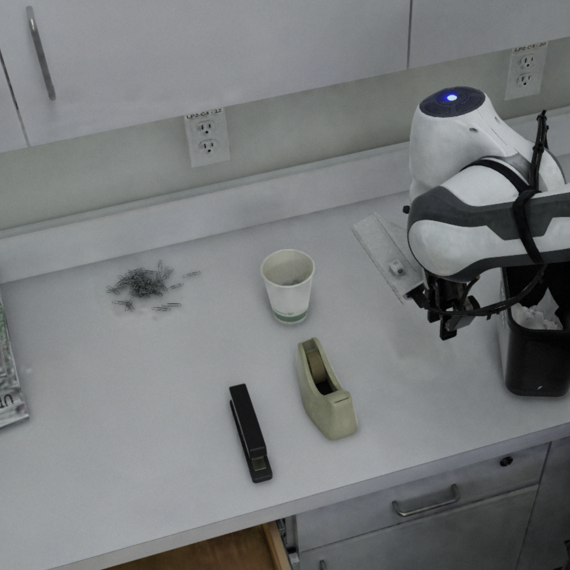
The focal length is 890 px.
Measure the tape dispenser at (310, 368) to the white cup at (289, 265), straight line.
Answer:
0.21 metres
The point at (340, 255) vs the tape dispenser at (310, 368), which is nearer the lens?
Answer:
the tape dispenser at (310, 368)
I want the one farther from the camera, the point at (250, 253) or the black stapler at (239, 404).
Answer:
the point at (250, 253)
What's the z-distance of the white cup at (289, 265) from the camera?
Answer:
1.49 metres
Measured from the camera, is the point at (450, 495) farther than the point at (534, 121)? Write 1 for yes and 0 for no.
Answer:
0
